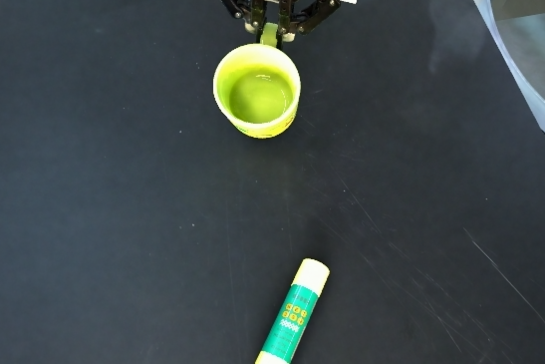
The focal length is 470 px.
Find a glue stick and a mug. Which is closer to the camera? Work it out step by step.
Glue stick: at (283, 348), depth ~ 43.2 cm
Mug: at (245, 89), depth ~ 55.4 cm
Depths: 43.2 < 55.4
Answer: glue stick
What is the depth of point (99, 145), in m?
0.534
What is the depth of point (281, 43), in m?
0.498
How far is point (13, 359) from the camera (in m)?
0.416
